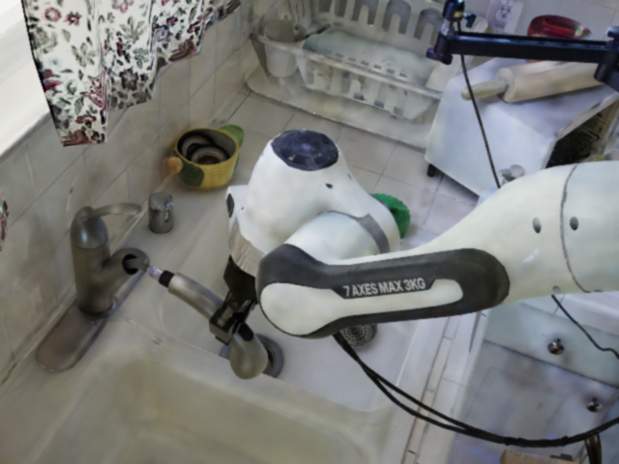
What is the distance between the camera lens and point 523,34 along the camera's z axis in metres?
1.73

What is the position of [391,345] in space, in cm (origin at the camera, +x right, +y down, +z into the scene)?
(15.5, 21.6, 145.0)

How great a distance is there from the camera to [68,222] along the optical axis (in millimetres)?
1114

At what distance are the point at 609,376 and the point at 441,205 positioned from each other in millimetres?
453

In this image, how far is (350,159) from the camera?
1525 millimetres

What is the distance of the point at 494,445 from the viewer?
1.70 meters

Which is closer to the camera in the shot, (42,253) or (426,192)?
(42,253)

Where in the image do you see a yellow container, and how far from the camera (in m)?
(191, 172), 1.358 m

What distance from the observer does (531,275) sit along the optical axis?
63.5 cm

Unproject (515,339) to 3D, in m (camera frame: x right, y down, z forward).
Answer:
(0.396, 0.208, 1.470)

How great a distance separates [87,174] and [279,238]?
420 mm

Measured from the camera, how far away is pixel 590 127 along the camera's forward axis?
5.139 feet

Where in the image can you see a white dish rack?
(361,43)

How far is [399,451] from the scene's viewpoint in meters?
1.07

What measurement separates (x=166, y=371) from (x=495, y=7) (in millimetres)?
1094

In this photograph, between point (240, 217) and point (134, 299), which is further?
point (134, 299)

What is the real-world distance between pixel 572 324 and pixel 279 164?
84.1 centimetres

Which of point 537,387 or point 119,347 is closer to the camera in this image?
point 119,347

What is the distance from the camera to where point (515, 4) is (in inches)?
66.26
